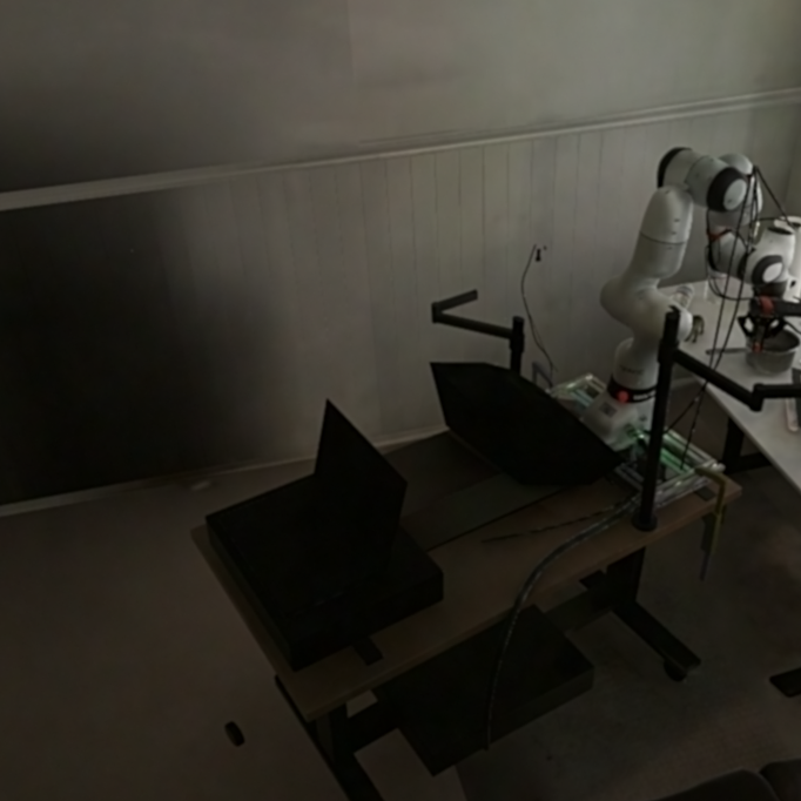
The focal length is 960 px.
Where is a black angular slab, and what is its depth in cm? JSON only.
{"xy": [515, 430], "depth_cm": 235.9}
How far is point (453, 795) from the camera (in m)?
2.541
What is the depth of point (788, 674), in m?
2.780
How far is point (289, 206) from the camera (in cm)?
318.8
